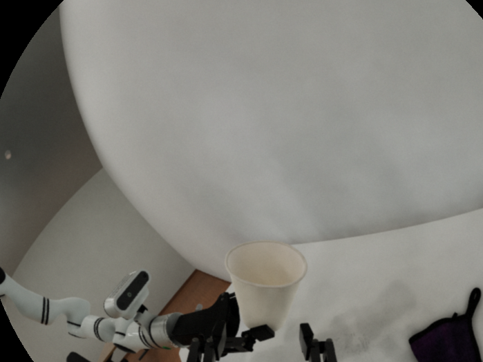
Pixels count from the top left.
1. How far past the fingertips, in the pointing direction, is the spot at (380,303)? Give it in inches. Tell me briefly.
5 inches more.
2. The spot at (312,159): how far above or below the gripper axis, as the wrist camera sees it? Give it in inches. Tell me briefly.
It's 8 inches up.
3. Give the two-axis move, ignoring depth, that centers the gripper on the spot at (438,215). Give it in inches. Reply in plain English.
14 inches right and 3 inches up to line up with the spot at (438,215).
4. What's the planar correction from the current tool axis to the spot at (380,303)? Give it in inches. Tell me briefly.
The gripper should go 8 inches right and 3 inches down.
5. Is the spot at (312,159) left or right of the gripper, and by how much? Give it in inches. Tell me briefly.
4 inches right to line up with the spot at (312,159).
